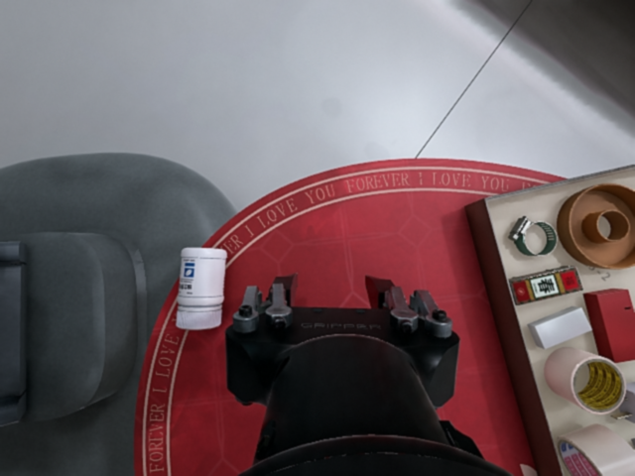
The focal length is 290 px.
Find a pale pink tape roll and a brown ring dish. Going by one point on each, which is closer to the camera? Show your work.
Pale pink tape roll: pixel (561, 367), depth ≈ 26.6 cm
Brown ring dish: pixel (589, 201), depth ≈ 29.7 cm
Compare the depths: 26.6 < 29.7
Answer: pale pink tape roll
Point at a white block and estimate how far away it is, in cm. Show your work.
Location: (545, 331)
Edge pixels: (532, 337), (586, 316)
Size in pixels = √((586 − 532)² + (337 − 316)²) = 58 px
Actual size ≈ 5.2 cm
Depth = focal length × actual size / size in pixels = 290 × 5.2 / 58 = 26.0 cm
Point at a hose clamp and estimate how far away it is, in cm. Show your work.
Location: (518, 241)
Edge pixels: (525, 254), (542, 221)
Size in pixels = √((542 − 525)² + (254 − 221)²) = 37 px
Actual size ≈ 3.7 cm
Depth = focal length × actual size / size in pixels = 290 × 3.7 / 37 = 29.0 cm
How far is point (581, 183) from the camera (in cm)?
30.0
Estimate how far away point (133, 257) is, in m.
0.45
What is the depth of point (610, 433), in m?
0.25
